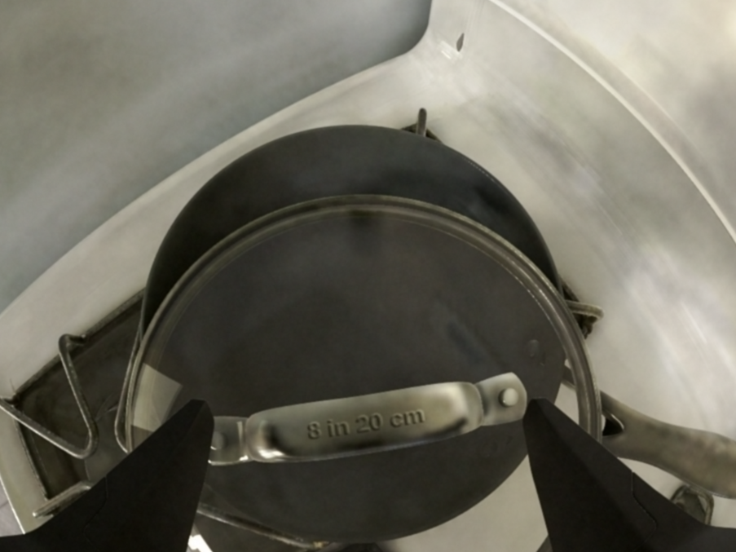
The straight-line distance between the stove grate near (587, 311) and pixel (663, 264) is 10.0cm.
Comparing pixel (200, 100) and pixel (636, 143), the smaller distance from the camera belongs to pixel (636, 143).
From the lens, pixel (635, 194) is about 23.1cm away.
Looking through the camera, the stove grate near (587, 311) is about 21.5cm away.
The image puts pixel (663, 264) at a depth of 23.5cm.
